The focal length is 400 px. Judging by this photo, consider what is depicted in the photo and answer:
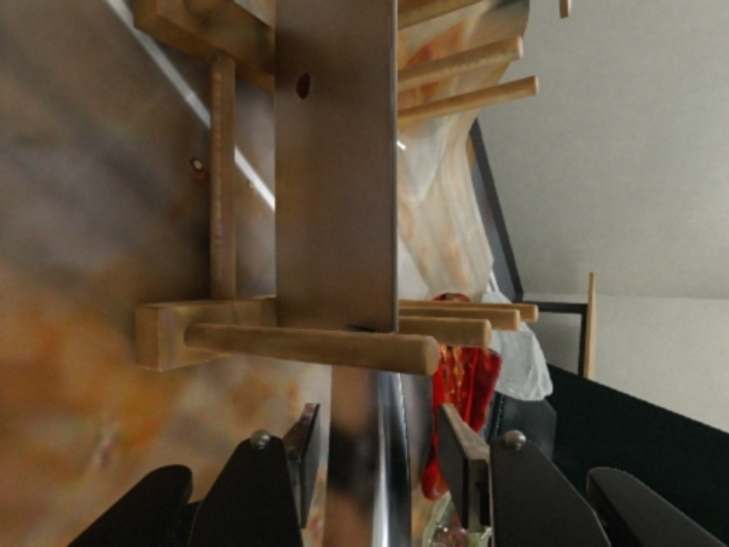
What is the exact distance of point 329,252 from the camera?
132 mm

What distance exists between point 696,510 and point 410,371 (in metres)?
0.623

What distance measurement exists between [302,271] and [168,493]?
8.3cm

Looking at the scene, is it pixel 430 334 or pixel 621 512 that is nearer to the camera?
pixel 621 512

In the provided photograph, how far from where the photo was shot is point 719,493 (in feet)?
1.623

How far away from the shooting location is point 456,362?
0.342m

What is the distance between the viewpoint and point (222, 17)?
0.149 m

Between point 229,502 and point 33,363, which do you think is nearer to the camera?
point 229,502

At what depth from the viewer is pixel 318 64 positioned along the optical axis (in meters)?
0.136

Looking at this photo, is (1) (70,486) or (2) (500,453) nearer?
(2) (500,453)

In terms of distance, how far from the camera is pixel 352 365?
0.101 meters

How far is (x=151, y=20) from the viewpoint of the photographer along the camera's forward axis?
5.21 inches

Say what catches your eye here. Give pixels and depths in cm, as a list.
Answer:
- wooden rack [218,27]: 14.8 cm

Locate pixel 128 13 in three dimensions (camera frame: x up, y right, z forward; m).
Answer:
(0.088, -0.079, 0.136)

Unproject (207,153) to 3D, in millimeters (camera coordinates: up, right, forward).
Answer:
(48, -63, 163)

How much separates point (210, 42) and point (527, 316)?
18.2 cm

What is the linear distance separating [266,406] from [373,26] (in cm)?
16.1

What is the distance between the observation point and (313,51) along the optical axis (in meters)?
0.139
